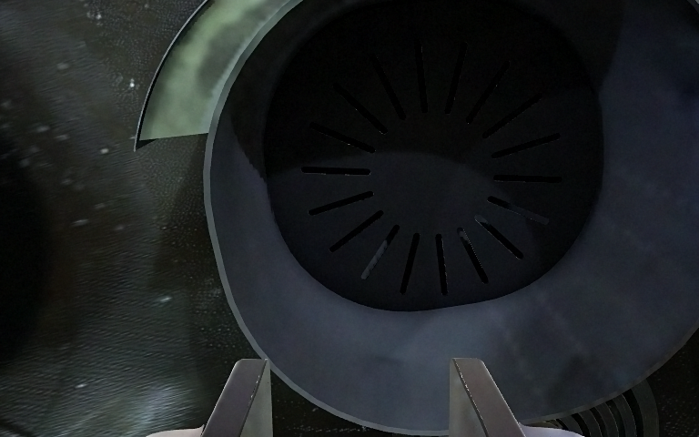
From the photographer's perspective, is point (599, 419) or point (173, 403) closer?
point (173, 403)

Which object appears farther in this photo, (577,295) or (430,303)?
(430,303)

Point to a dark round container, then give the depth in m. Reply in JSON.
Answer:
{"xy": [434, 196], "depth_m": 0.342}

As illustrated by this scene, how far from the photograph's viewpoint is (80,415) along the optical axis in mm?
419

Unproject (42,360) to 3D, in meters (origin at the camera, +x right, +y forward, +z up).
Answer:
(-0.212, 0.408, -0.098)

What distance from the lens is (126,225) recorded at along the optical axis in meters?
0.384

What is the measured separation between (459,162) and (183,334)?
218mm

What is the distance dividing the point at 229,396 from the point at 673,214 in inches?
9.25

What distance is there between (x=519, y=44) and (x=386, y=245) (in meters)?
0.141

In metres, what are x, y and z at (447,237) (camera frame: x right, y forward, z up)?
(0.058, 0.348, -0.011)

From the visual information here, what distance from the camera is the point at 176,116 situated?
0.212 m

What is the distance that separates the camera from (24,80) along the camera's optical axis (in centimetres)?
36.1

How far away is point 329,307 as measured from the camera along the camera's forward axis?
334mm

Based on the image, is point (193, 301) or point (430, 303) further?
point (193, 301)

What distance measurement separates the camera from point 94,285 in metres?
0.394

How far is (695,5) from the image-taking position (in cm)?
20.1

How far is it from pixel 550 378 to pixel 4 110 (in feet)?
1.145

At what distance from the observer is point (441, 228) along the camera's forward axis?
347mm
